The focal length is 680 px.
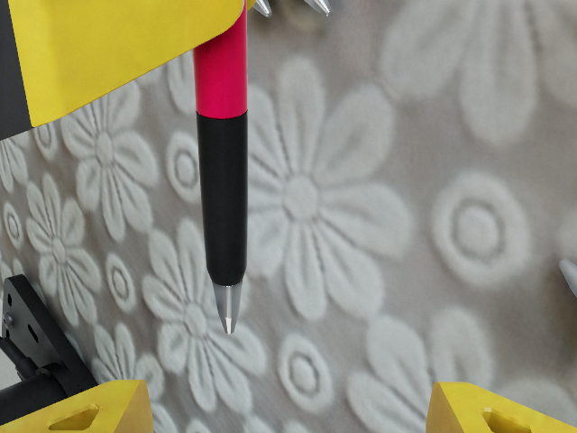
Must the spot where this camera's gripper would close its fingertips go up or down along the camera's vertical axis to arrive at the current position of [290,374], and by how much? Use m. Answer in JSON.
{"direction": "down", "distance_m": 0.033}

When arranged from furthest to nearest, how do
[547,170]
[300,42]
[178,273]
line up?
[178,273] > [300,42] > [547,170]

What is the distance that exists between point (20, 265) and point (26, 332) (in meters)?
0.05

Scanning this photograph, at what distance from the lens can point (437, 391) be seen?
9.7 cm

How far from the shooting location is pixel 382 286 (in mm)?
216

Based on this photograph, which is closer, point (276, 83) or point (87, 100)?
point (87, 100)

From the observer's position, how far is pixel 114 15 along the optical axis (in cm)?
10.0

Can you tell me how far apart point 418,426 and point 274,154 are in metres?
0.10

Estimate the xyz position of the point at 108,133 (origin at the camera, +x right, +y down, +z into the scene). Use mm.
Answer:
(-86, -40, 324)

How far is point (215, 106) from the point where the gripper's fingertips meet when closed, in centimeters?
5.6

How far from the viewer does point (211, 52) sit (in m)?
0.12

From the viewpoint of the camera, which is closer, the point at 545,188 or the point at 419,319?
the point at 545,188

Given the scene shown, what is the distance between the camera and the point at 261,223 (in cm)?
25.4

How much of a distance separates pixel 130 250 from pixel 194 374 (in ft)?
0.23

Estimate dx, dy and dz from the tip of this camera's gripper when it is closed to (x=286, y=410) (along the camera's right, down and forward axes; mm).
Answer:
(-1, 50, 169)

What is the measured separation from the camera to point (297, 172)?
0.764 ft

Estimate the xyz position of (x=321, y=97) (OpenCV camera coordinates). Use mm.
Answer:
(11, -38, 217)

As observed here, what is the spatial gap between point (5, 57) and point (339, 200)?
13.8 cm

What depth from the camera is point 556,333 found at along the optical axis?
0.576ft

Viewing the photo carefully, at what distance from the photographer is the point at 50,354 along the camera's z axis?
419 mm

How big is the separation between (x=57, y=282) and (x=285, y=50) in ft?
0.84

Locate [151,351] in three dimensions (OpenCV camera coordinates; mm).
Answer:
(-70, 69, 345)

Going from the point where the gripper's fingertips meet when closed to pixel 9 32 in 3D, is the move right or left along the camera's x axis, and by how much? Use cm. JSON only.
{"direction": "left", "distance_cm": 3.9}

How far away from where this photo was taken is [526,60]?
164mm

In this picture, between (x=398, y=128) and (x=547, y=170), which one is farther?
(x=398, y=128)

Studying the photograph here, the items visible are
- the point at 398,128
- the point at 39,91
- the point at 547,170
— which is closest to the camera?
the point at 39,91

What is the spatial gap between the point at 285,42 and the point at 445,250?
8.6 centimetres
